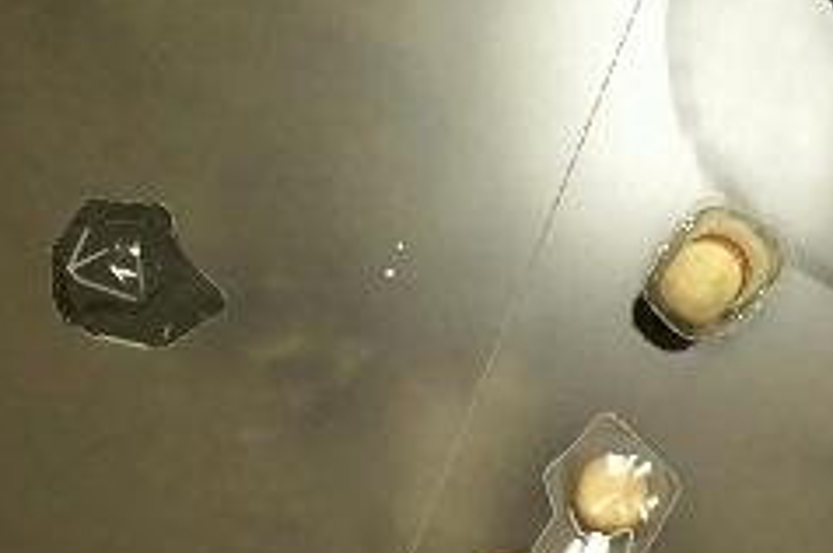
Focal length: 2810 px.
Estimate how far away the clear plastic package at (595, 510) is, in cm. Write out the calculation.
Real size ≈ 3.8 cm
Edges: (542, 479), (650, 542)
Apparent size = √((650 - 542)² + (542 - 479)²) = 125 px
Depth = focal length · real size / apparent size = 2810 · 3.8 / 125 = 85.4 cm
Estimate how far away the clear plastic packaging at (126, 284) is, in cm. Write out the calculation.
Real size ≈ 4.9 cm
Edges: (79, 210), (166, 345)
Apparent size = √((166 - 79)² + (345 - 210)²) = 161 px
Depth = focal length · real size / apparent size = 2810 · 4.9 / 161 = 85.5 cm
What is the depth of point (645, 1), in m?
0.879
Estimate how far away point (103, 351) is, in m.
0.847
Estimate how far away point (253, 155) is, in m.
0.859
